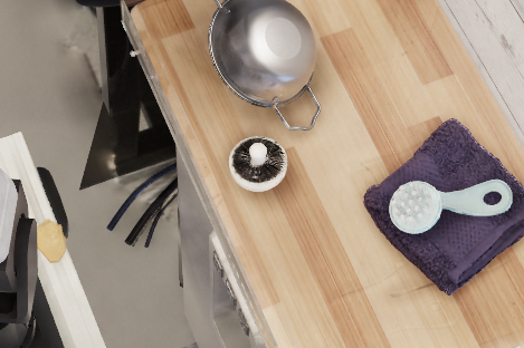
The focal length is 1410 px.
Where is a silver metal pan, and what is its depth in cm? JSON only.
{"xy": [269, 38], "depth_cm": 110.1}
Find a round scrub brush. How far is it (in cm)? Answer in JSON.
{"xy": [409, 206], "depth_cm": 108.3}
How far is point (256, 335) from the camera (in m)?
1.161
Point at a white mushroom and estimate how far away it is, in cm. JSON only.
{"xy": [250, 173], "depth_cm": 108.4}
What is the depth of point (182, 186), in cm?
134.1
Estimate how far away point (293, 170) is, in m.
1.115
